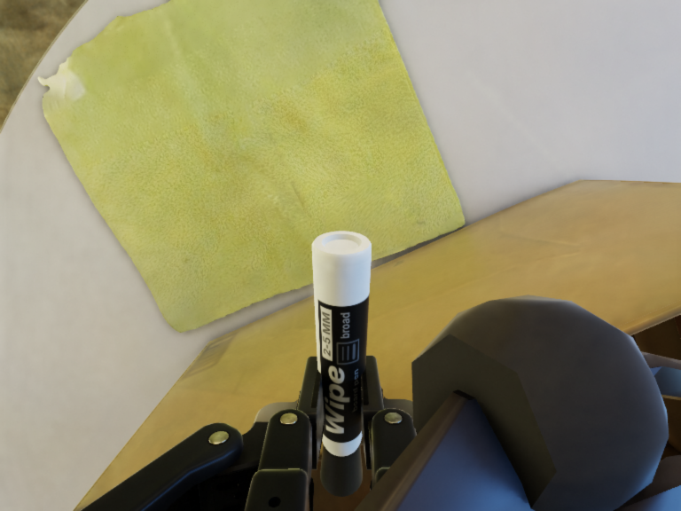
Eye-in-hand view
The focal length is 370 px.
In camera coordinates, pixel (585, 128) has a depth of three hundred eighty-nine millimetres.
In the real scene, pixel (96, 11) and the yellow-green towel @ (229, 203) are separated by two hundred twenty-five millimetres, point to point.
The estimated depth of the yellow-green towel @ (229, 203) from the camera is four hundred three millimetres.
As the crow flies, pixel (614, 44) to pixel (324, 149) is three hundred eleven millimetres.
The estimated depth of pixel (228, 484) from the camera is ninety-three millimetres.
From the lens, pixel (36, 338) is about four hundred forty-three millimetres away.
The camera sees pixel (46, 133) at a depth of three hundred ninety-two millimetres.
